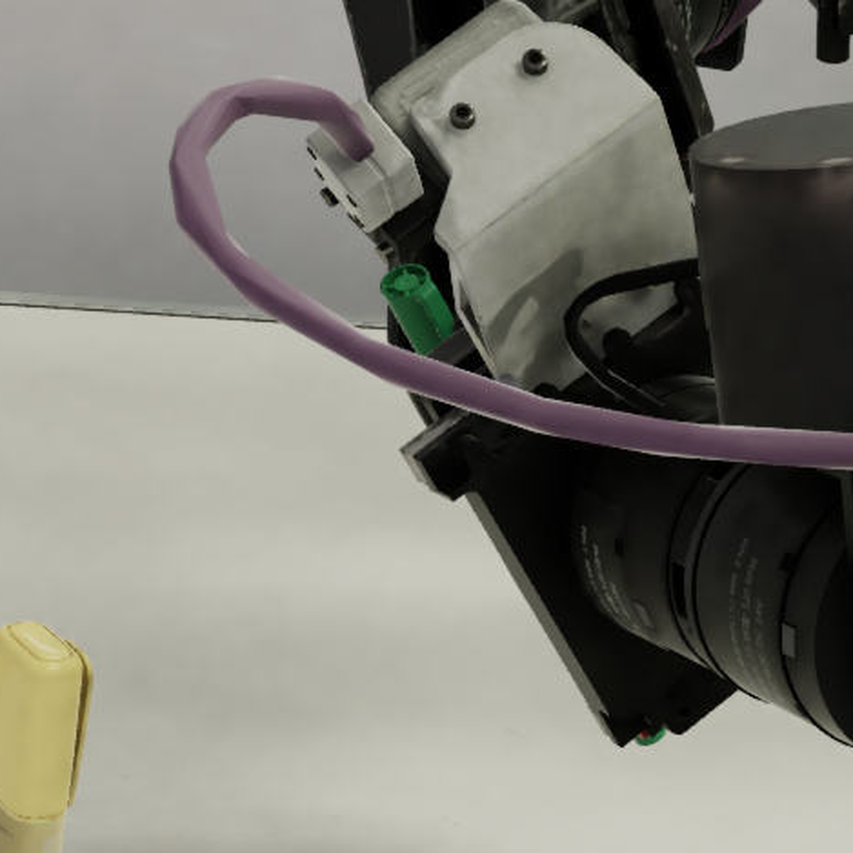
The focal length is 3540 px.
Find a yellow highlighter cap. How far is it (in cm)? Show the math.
Location: (28, 721)
Edges: (21, 815), (48, 627)
Span in the image = √((48 − 21)² + (815 − 627)²) = 190 px
Real span ≈ 4.3 cm
Distance from the camera = focal length × real span / span in the image = 3540 × 4.3 / 190 = 80.1 cm
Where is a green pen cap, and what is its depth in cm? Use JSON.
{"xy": [415, 299], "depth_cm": 82.9}
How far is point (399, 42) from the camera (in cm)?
87.1
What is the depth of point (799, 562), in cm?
67.7
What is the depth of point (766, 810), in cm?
100.2
